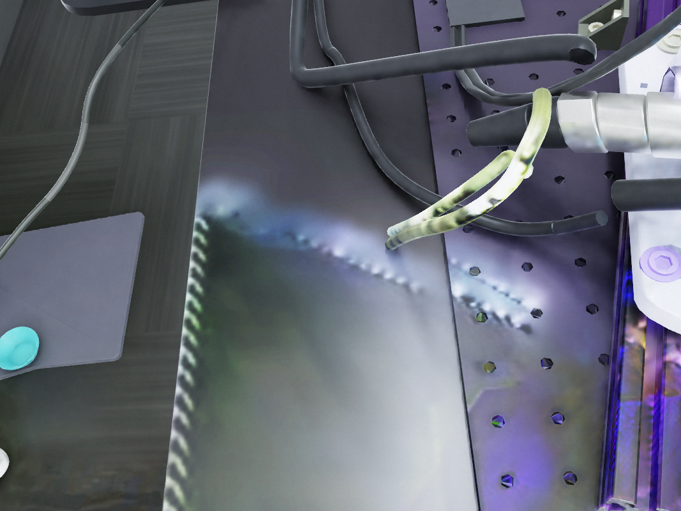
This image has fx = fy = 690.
how far the dark grey cord at pixel (408, 183) from the teal dish at pixel (14, 354)
A. 74.0 cm
B. 129.4 cm

B

how far the spot at (113, 292) from the spot at (657, 57)
A. 254.0 cm
B. 490.7 cm
C. 68.1 cm
D. 131.5 cm

D

how far the spot at (574, 170) from the spot at (300, 184)
A. 15.0 cm
B. 8.1 cm

A

how far the spot at (478, 49) from the spot at (112, 229)
A. 281.4 cm
B. 66.5 cm
C. 136.8 cm
D. 579.0 cm

C

